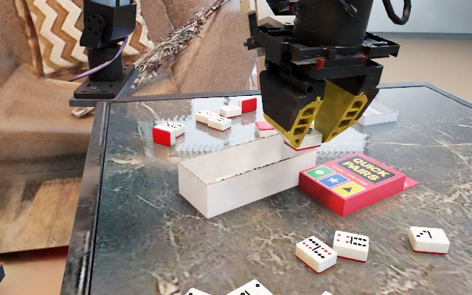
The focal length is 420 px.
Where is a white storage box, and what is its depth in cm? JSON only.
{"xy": [197, 178], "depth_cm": 41.2}
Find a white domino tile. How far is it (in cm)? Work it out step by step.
Position in the image: (224, 125)
Edges: (207, 119), (231, 127)
Size in the image = sqrt((231 - 207)^2 + (127 - 119)^2) = 25 px
Real size ≈ 3.6 cm
Depth = focal length * real size / size in the image = 420 * 3.6 / 25 = 60.5 cm
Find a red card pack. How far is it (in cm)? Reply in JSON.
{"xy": [343, 186], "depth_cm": 43.7}
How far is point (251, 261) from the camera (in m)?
0.360
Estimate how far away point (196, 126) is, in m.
0.627
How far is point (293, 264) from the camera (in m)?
0.358
